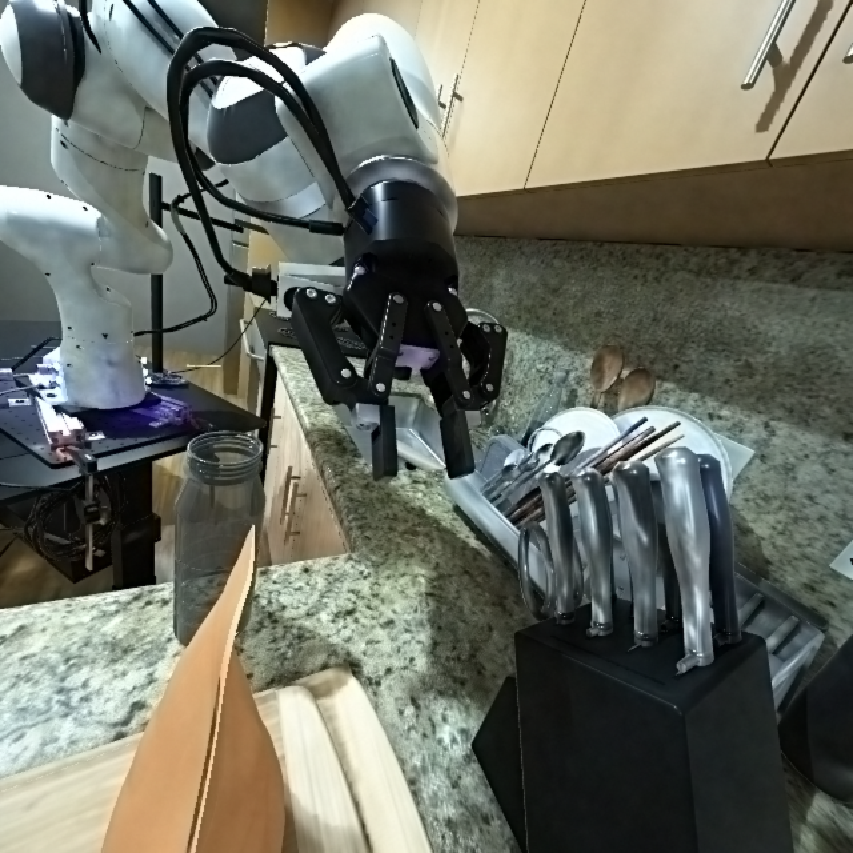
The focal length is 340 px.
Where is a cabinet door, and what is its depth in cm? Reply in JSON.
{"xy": [323, 527], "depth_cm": 76.7}
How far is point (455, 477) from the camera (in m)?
0.199
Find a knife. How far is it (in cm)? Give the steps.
Position in the image: (551, 481)
Edges: (551, 472), (569, 623)
Apparent size = sqrt((569 - 551)^2 + (623 - 472)^2) = 152 px
True size: about 11.7 cm
Depth = focal length * true size / apparent size = 340 * 11.7 / 152 = 26.2 cm
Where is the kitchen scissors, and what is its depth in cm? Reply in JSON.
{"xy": [532, 524], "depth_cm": 32.2}
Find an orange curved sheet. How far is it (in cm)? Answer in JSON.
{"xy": [201, 751], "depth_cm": 13.0}
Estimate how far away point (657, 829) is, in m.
0.174
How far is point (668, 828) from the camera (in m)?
0.170
